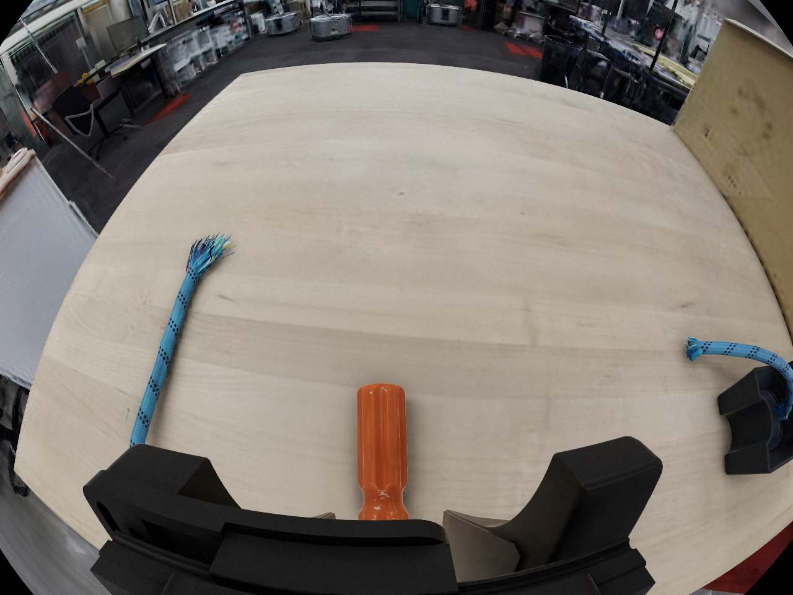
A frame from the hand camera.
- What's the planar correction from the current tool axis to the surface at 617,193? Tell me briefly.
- Go 0.296 meters right and 0.200 meters up.
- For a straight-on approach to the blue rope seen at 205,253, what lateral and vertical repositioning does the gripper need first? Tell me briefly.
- 0.166 meters left and 0.120 meters up should do it.
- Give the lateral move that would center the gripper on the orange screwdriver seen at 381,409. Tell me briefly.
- From here, 0.004 meters left.
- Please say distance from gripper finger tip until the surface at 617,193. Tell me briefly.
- Approximately 0.429 meters.
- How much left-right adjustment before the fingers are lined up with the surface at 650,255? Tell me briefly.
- 0.292 meters right, approximately.
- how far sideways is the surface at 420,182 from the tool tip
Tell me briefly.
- About 0.035 meters right, I think.
